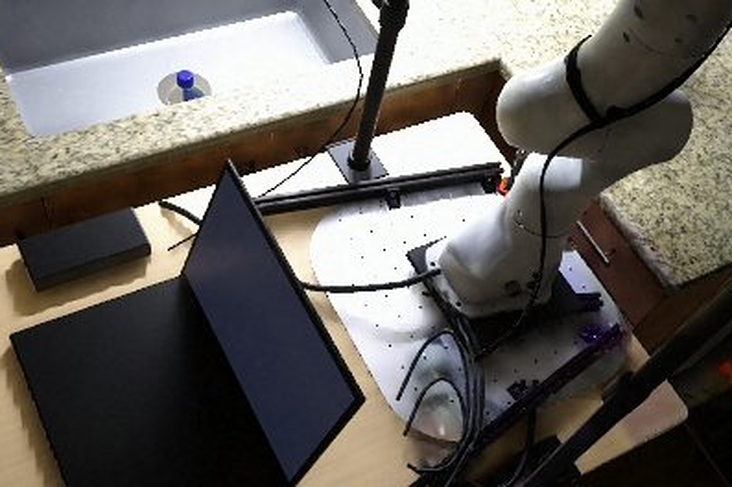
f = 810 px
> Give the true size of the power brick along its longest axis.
My estimate is 7 inches.
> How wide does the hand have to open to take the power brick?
3 inches wide.
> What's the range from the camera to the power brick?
Around 47 inches.
